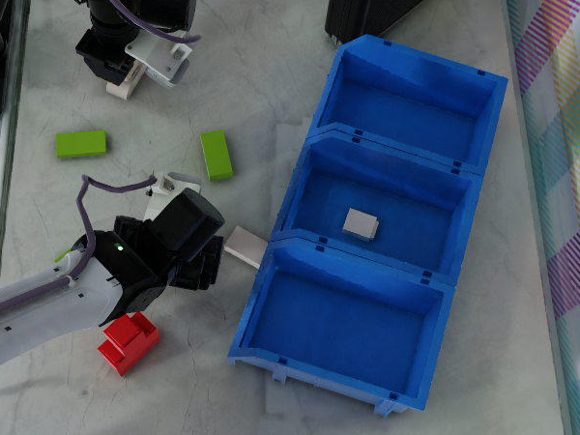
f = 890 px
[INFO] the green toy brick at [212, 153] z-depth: 1210 mm
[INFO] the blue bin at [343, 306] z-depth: 1166 mm
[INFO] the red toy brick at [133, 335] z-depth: 1043 mm
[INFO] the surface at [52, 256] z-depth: 1173 mm
